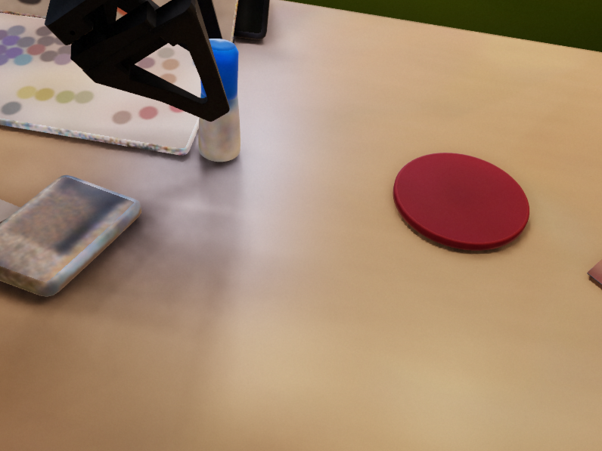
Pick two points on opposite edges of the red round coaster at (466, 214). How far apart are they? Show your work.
Physical span: about 8.8 cm
Edges: (395, 179), (526, 223)
Span in the image = sqrt((526 - 395)^2 + (223 - 179)^2) = 138 px
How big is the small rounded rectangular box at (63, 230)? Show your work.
Physical span: about 8.5 cm
Edges: (0, 280), (114, 191)
Span in the image = sqrt((114 - 0)^2 + (280 - 191)^2) = 145 px
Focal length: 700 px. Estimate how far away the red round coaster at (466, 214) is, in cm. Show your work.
Depth = focal length * physical span / span in the image = 700 * 8.8 / 138 = 44.6 cm
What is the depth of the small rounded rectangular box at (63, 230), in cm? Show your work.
Depth = focal length * physical span / span in the image = 700 * 8.5 / 145 = 41.0 cm
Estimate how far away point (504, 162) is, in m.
0.49
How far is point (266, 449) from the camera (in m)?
0.33
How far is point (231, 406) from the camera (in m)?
0.34
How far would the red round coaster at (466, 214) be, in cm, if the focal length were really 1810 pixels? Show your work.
Depth = focal length * physical span / span in the image = 1810 * 8.8 / 138 = 115.4 cm
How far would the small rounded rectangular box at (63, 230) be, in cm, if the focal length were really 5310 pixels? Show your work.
Depth = focal length * physical span / span in the image = 5310 * 8.5 / 145 = 311.3 cm
